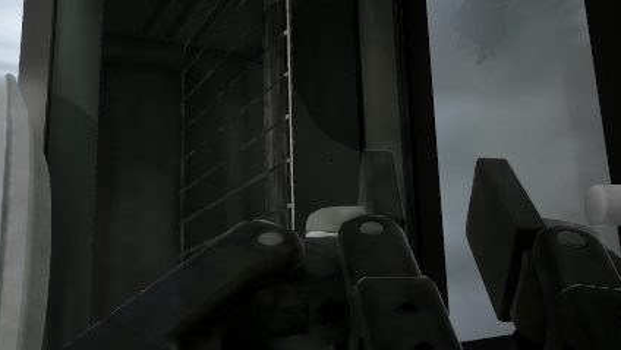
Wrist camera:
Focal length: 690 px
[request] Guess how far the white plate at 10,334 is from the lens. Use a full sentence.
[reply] The z-distance from the camera to the white plate at 10,334 is 22.3 centimetres.
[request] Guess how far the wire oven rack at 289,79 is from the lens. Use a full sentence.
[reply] The z-distance from the camera to the wire oven rack at 289,79 is 37.3 centimetres.
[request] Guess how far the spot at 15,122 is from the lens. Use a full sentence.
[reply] The z-distance from the camera to the spot at 15,122 is 24.1 centimetres.
